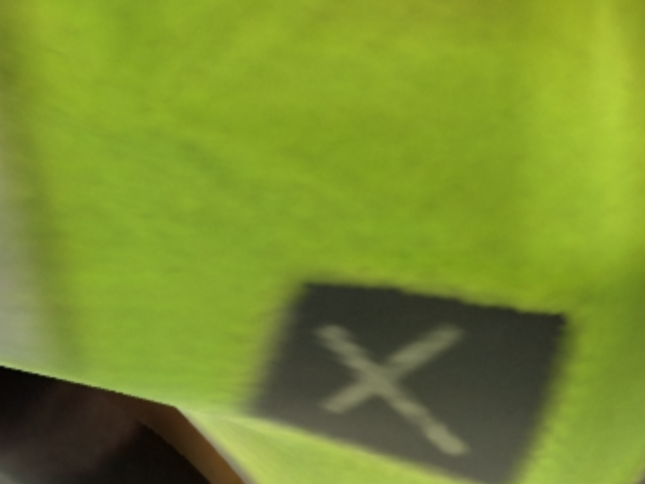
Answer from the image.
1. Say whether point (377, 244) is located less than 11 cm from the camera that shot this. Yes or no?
Yes
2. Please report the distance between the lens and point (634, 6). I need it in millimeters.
70 mm
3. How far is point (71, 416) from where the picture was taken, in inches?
3.9 in
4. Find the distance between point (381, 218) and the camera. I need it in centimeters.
6.3 cm
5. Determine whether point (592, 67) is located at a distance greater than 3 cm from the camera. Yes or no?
Yes
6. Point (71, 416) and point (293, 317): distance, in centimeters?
4.0 cm
